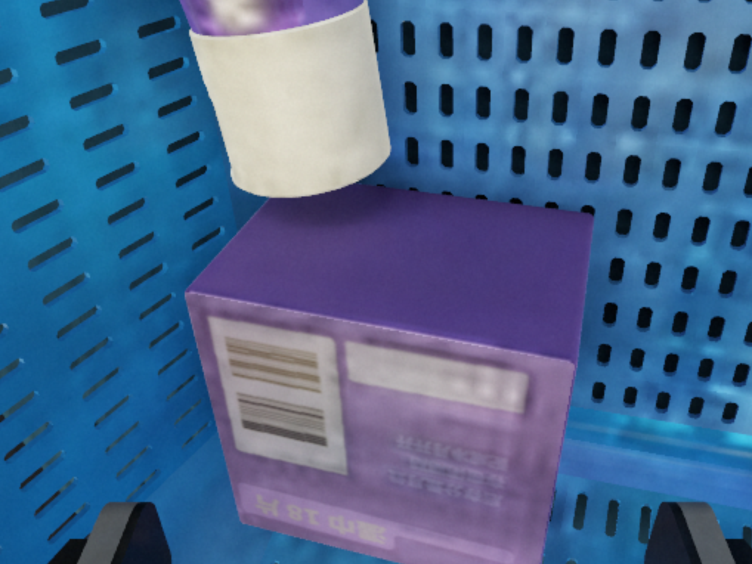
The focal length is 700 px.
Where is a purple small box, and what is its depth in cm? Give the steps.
Position in the image: (390, 439)
Edge pixels: (199, 358), (570, 405)
Size in the image = √((570 - 199)² + (405 - 358)²) = 374 px
Physical size ≈ 6.7 cm
Depth = focal length · physical size / size in the image = 700 · 6.7 / 374 = 12.5 cm
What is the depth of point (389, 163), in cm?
15.1
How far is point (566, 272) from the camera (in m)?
0.13
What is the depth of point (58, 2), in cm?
15.6
